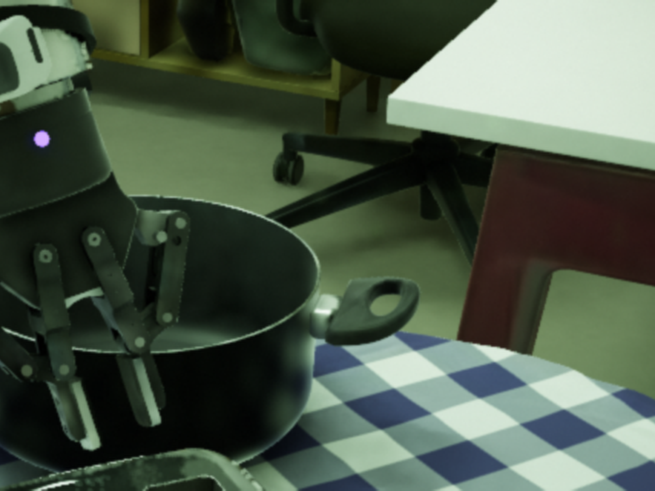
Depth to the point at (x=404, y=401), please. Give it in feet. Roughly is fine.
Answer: 4 feet.
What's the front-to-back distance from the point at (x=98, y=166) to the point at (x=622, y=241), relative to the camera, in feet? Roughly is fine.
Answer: 3 feet.
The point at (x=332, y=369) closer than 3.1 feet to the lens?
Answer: No.
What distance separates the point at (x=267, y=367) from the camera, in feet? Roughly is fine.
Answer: 4 feet.
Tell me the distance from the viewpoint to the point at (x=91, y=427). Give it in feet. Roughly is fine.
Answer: 3 feet.
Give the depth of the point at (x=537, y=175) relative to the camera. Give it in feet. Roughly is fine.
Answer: 6 feet.
